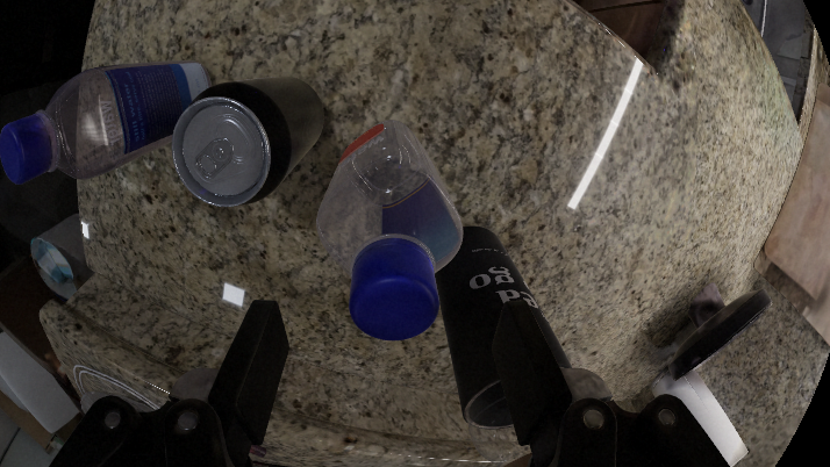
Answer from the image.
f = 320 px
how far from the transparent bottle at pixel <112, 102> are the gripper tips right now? Approx. 17.0 cm
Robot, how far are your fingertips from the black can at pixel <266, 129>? Approx. 9.7 cm
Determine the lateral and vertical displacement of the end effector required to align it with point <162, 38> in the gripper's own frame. 20.0 cm left; 12.2 cm up
